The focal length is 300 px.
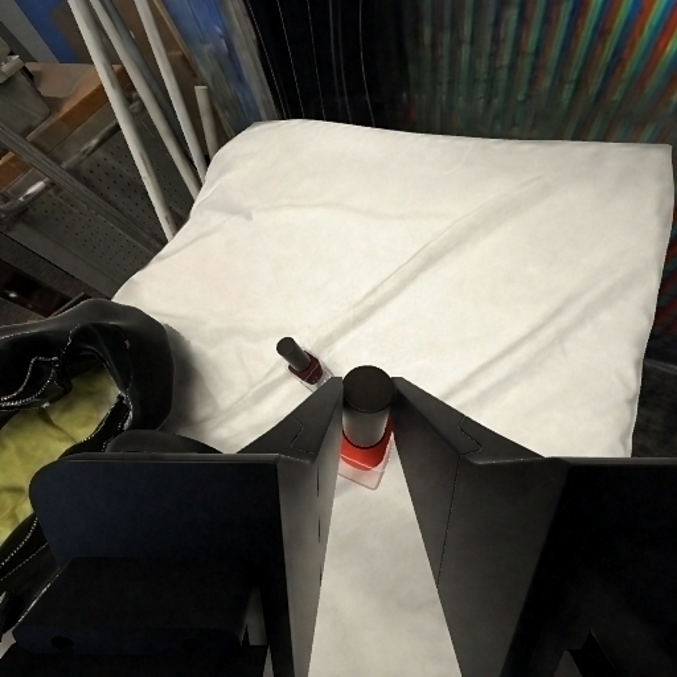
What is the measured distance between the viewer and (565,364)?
25.8 centimetres

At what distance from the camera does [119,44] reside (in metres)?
0.776

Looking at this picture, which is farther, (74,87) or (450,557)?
(74,87)

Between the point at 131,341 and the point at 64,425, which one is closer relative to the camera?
the point at 131,341

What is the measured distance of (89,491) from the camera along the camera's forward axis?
0.034 meters

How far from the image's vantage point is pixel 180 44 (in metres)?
1.145

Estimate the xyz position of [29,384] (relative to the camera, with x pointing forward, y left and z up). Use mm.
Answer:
(241, 245, -36)

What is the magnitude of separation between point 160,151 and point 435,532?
4.134 feet

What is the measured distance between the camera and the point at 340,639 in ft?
0.694

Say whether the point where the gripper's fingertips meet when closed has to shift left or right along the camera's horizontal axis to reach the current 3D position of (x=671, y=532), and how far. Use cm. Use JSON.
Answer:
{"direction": "right", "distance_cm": 3.0}

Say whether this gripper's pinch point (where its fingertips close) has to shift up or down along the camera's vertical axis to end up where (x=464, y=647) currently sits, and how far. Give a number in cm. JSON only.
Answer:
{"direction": "down", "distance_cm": 3.9}

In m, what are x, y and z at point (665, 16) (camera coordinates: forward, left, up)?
(0.487, -0.524, 0.516)

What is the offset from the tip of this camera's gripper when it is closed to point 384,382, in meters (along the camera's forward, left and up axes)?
(-0.011, -0.006, 0.005)

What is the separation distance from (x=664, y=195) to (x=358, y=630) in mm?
472

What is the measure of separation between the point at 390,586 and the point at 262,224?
1.482 ft

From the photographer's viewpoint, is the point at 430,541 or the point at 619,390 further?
the point at 619,390

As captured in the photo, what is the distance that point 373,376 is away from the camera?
98mm

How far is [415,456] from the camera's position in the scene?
0.078 m

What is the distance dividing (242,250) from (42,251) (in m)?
0.749

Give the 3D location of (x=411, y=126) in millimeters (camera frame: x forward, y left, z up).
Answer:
(894, -216, 624)

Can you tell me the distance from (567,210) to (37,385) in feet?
1.708

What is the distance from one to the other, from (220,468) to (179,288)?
47.3 centimetres

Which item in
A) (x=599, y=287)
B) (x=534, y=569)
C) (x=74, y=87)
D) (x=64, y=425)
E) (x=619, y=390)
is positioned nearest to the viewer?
(x=534, y=569)

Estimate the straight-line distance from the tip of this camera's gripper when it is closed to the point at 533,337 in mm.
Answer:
224

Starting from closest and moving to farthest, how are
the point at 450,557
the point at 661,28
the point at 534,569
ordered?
the point at 534,569, the point at 450,557, the point at 661,28

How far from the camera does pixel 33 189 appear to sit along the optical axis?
0.726 metres

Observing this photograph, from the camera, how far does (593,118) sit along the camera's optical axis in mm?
639
